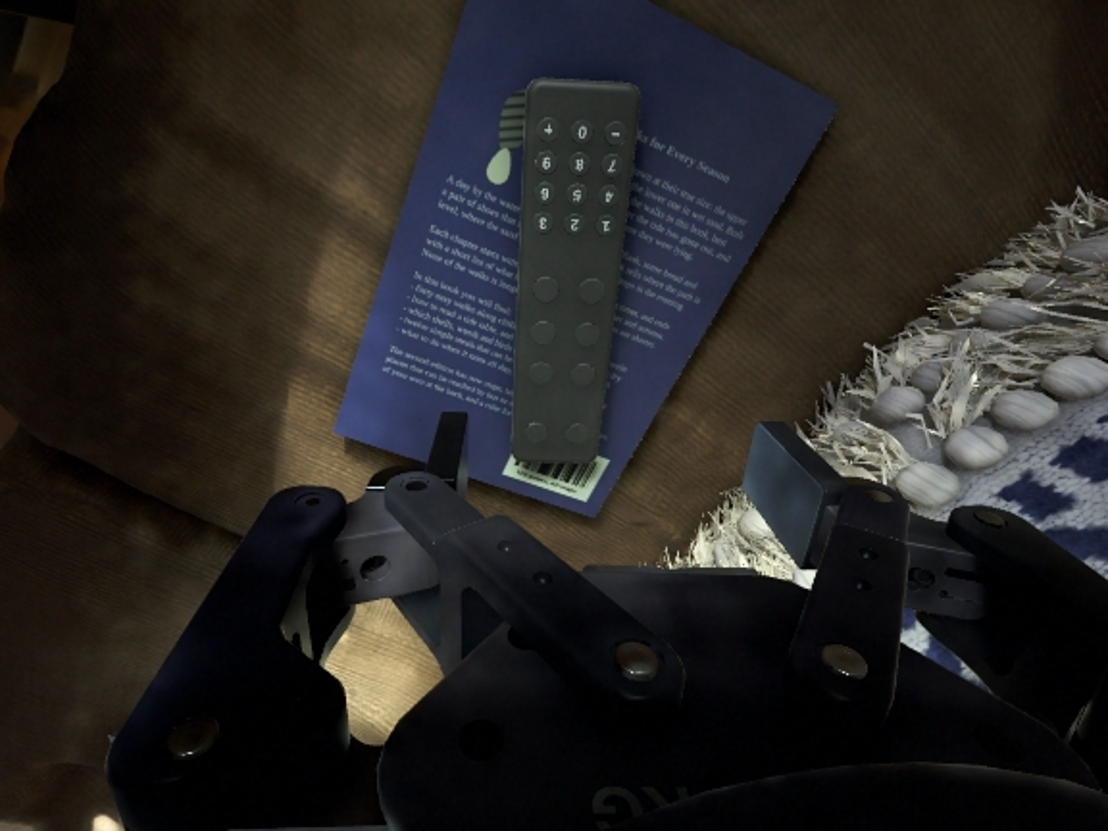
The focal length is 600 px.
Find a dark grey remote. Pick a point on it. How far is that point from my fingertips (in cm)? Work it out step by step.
Where the fingertips would meet: at (604, 433), depth ~ 17.1 cm
Dark grey remote: at (558, 379), depth ~ 28.0 cm
Forward = object depth - fingertip depth = 28.0 - 17.1 = 10.9 cm
Right of the fingertips ~ -0.7 cm
Down from the fingertips ~ -2.2 cm
Total distance = sqrt(forward**2 + right**2 + down**2) = sqrt(10.9**2 + (-0.7)**2 + (-2.2)**2) = 11.1 cm
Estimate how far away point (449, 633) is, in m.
0.101
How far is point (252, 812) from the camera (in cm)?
6.6
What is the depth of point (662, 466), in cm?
34.4
